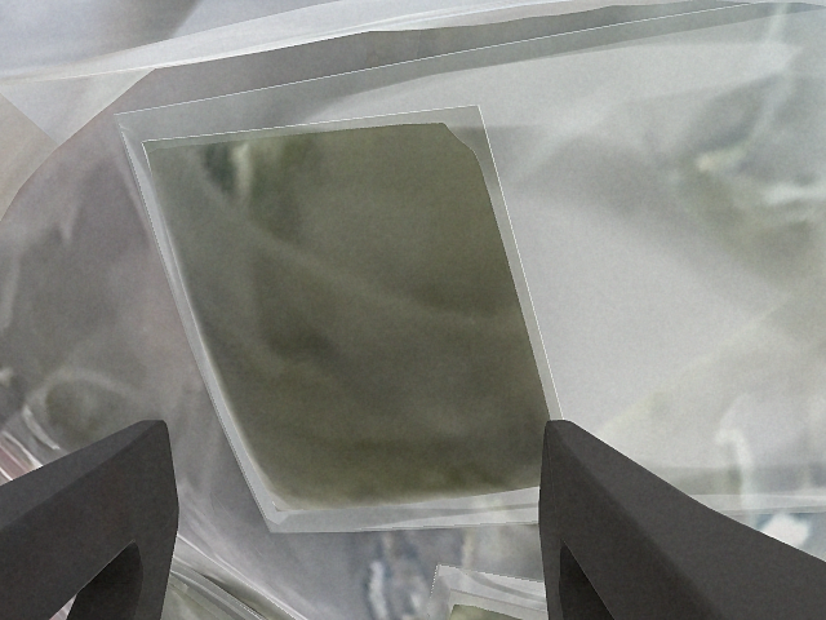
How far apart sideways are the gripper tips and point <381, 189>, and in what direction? Right 3 mm
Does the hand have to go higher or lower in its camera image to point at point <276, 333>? Up
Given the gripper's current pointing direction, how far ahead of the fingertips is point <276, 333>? Around 7 mm
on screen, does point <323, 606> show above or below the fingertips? Below
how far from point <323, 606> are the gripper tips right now Around 48 mm
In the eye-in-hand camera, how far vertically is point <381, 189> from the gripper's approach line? Up 31 mm
